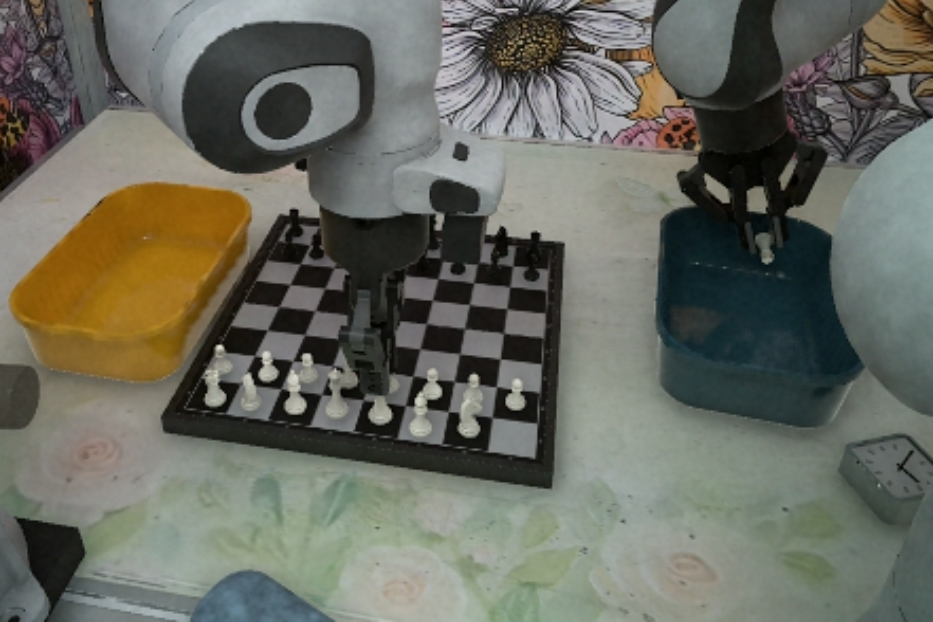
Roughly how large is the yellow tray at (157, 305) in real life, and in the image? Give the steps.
Physical size ≈ 25.3 cm
Edge pixels: (53, 370), (232, 191)
Size in the image = √((232 - 53)² + (370 - 191)²) = 253 px
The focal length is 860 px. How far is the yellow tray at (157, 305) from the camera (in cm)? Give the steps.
Distance = focal length × physical size / size in the image = 860 × 25.3 / 253 = 86.0 cm
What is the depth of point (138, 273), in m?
0.89
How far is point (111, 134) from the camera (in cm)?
116.9
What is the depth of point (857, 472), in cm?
63.8
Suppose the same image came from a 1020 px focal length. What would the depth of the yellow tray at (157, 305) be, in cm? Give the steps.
Distance = focal length × physical size / size in the image = 1020 × 25.3 / 253 = 102.0 cm
